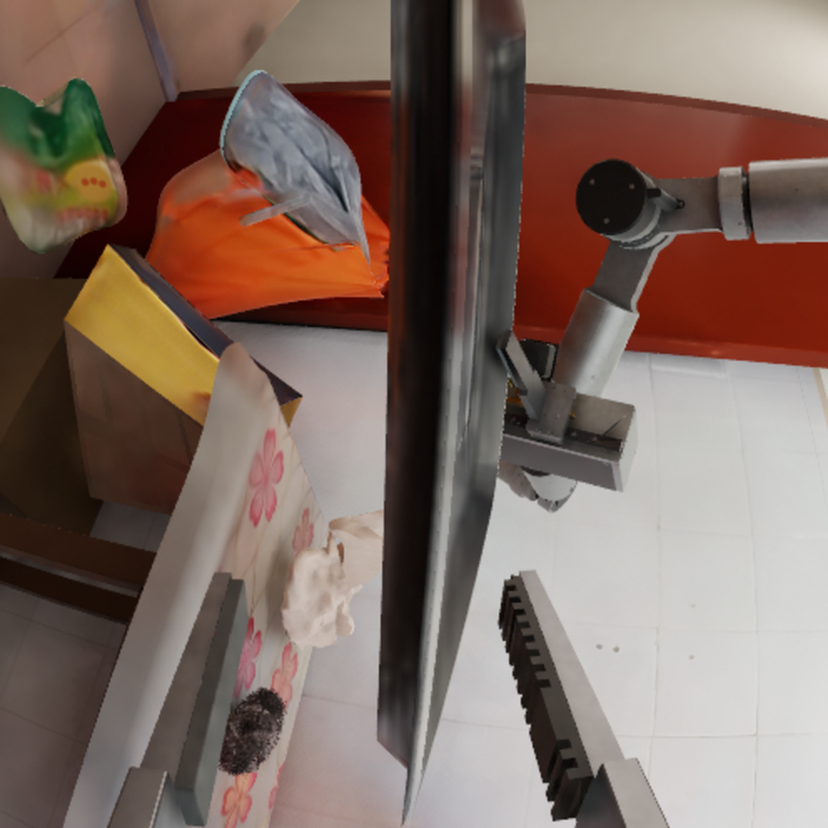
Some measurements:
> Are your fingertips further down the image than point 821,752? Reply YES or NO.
NO.
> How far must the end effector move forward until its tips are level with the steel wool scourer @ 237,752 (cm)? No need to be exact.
About 23 cm.
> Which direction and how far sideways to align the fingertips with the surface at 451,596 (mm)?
Right by 43 mm.
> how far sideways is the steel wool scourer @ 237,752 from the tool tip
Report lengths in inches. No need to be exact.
Left by 4 in.
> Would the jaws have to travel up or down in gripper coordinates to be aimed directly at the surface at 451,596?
Down.
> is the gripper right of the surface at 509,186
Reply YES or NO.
NO.
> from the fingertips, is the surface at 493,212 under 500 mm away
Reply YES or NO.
YES.
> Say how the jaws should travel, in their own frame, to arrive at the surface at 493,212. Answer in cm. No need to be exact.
Right by 7 cm; up by 6 cm; forward by 25 cm.
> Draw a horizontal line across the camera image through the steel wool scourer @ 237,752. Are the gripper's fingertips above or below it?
Above.
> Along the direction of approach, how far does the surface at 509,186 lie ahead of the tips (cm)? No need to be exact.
About 25 cm.
